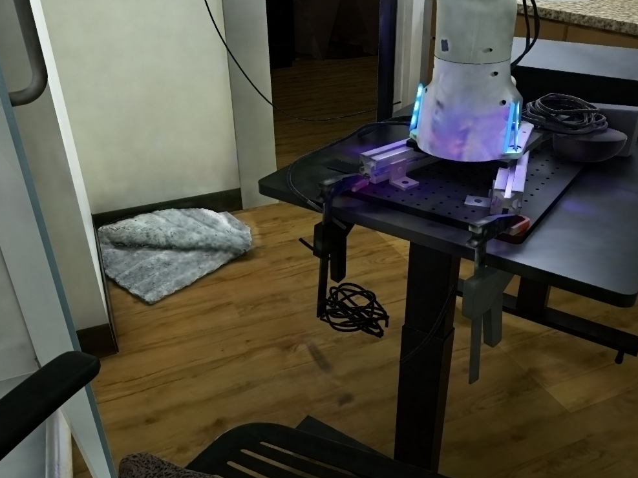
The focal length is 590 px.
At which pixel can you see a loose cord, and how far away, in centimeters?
[379, 123], 103.2 centimeters

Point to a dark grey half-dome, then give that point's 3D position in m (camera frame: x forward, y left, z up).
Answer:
(584,152), at (0.974, -0.441, 0.145)

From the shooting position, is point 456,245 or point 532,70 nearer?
point 456,245

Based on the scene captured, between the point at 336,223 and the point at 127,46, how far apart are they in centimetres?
159.4

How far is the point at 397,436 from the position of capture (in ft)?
3.805

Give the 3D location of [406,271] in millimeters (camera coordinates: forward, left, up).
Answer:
(2130, -320, -119)

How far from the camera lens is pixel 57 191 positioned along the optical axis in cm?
149.7

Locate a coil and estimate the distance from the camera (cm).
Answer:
(548, 103), 106.5 cm

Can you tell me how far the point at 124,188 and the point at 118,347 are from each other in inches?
32.08

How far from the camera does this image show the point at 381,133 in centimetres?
119.2

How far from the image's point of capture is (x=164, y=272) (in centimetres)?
213.7

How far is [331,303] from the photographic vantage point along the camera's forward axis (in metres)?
1.064

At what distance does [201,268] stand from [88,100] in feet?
2.471

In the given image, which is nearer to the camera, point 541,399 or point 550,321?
point 541,399

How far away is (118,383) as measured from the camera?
165.1cm

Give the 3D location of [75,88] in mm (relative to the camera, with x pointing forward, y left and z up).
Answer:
(2147, 890, 551)

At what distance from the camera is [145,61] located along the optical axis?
86.49 inches

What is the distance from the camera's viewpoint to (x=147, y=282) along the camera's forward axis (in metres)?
2.085

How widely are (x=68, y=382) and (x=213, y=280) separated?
150.7cm

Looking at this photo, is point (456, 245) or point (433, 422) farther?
point (433, 422)

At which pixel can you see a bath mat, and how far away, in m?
(176, 245), 2.287 m

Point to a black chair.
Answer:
(246, 437)
